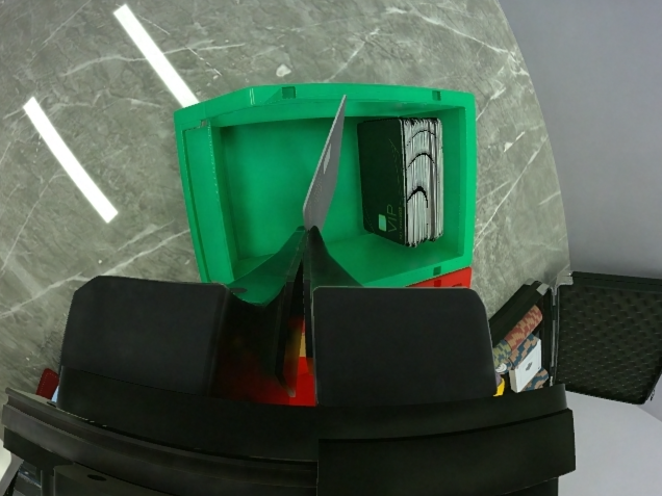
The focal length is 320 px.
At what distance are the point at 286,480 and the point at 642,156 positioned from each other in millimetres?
417

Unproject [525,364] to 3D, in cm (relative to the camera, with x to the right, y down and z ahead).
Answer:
(29.8, 17.9, 41.2)

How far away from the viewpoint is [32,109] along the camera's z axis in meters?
0.140

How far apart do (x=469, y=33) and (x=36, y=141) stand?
0.384 meters

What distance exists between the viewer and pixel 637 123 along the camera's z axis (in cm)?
20.9

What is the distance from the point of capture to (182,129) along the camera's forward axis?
161mm

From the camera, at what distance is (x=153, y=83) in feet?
0.569

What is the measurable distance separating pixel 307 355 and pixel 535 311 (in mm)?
403

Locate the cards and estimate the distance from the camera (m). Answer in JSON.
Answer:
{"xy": [433, 173], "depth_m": 0.210}

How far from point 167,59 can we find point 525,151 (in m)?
0.373

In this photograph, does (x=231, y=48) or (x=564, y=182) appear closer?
(x=231, y=48)

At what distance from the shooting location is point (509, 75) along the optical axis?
0.286 meters

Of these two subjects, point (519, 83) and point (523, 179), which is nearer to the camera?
point (519, 83)

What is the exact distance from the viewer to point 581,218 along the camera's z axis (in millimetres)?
371

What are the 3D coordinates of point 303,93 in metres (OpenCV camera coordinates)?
(-0.013, -0.073, 0.140)

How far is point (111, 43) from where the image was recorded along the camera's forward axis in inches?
5.96

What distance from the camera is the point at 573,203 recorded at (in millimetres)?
369

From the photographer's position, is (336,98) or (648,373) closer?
(336,98)
